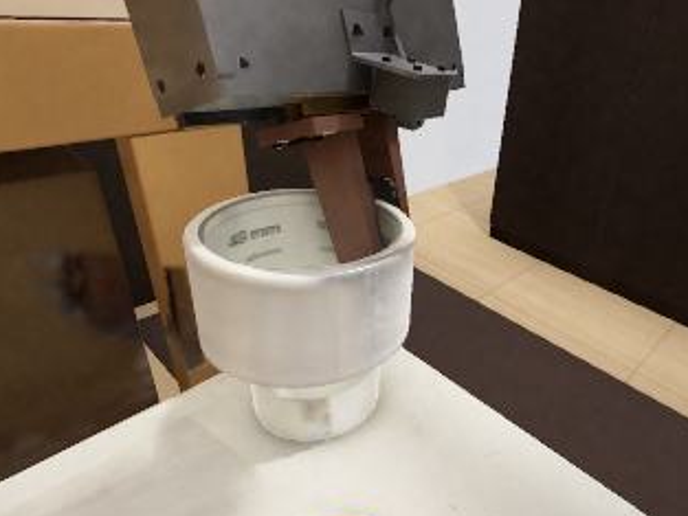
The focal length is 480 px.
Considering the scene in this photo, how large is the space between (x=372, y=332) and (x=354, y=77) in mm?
103

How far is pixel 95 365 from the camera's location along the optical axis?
752 millimetres

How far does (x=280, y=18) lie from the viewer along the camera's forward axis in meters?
0.175

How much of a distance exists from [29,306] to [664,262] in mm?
1751

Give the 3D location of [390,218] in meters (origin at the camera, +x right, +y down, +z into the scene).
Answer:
(0.025, -0.018, 0.219)

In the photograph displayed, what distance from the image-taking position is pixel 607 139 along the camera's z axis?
157.2 cm

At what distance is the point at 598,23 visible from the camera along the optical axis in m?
1.479

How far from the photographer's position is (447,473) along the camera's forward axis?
0.357m

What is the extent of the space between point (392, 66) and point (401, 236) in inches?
2.57

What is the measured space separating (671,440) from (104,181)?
176.6 cm

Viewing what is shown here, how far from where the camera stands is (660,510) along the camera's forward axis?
0.989m

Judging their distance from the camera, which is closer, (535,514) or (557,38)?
(535,514)

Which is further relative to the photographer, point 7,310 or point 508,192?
point 508,192

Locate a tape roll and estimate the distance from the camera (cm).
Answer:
(291, 299), 17.1 cm

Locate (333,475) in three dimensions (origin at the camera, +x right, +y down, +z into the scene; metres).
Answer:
(-0.001, 0.160, 0.366)

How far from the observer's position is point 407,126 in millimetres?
195

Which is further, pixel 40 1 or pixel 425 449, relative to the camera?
pixel 40 1

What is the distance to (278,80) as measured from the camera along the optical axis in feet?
0.574
